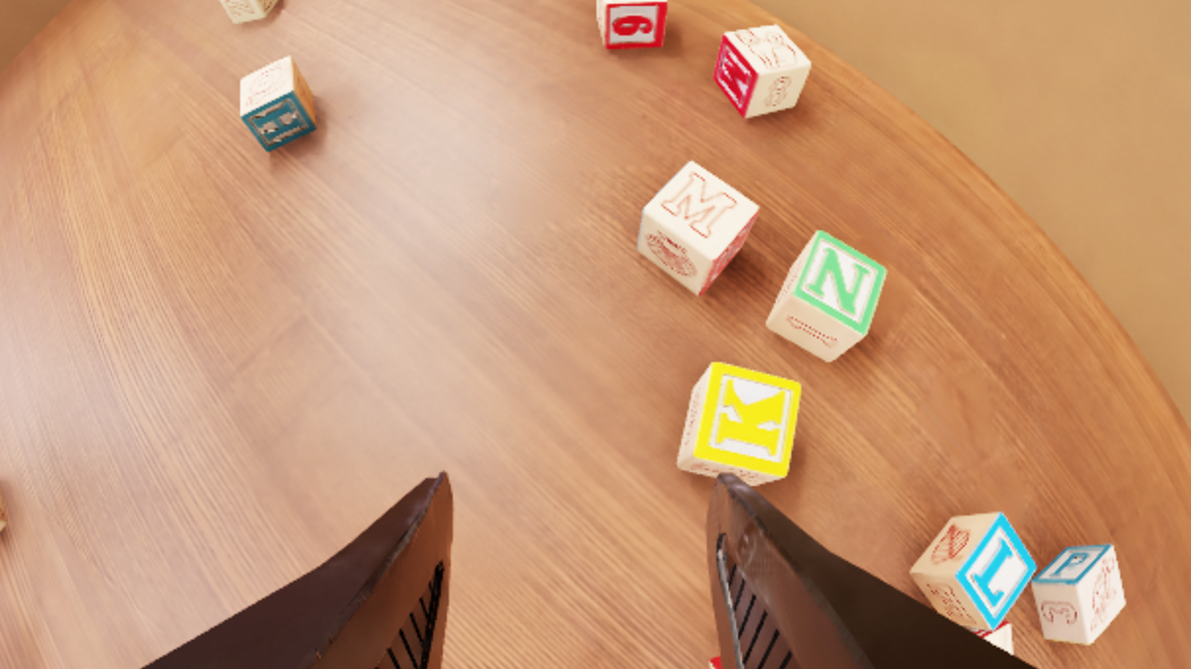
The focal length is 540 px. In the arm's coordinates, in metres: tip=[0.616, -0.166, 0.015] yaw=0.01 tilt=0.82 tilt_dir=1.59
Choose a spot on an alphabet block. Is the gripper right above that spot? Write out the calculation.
Alphabet block: at (829, 280)
Going straight down, the gripper lands at: (583, 511)
Offset right in the image ~ 0.085 m
Offset up in the image ~ 0.069 m
Image right, in the arm's axes = (cos(yaw), sin(yaw)) = (cos(0.01), sin(0.01)) = (1.000, 0.010)
Image up, in the arm's axes = (-sin(yaw), cos(yaw)) = (-0.010, 1.000)
Move = offset right * image right + offset up * image up = 0.085 * (1.000, 0.010) + 0.069 * (-0.010, 1.000) = (0.084, 0.070) m
Goal = tip + move = (0.616, -0.166) + (0.084, 0.070) = (0.700, -0.096) m
Distance to move = sqrt(0.084**2 + 0.070**2) = 0.109 m
Lined up (within 0.02 m)? 0.109 >= 0.02, so no
